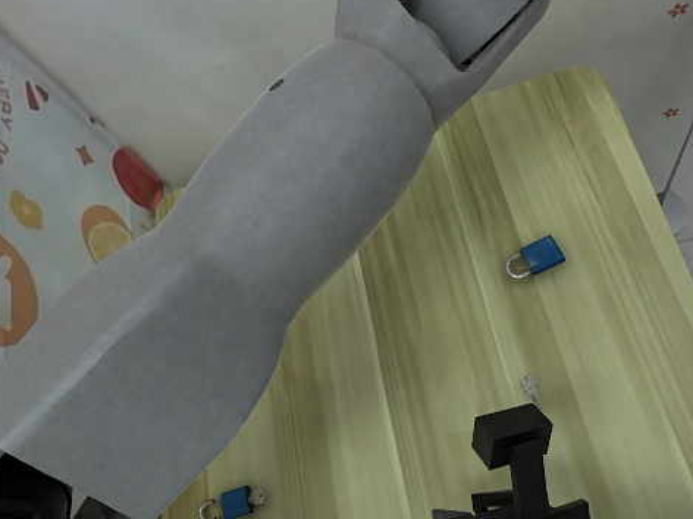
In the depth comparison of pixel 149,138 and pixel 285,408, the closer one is pixel 285,408.
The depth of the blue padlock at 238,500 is 60.5 cm.
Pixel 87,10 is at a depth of 59.7 cm.
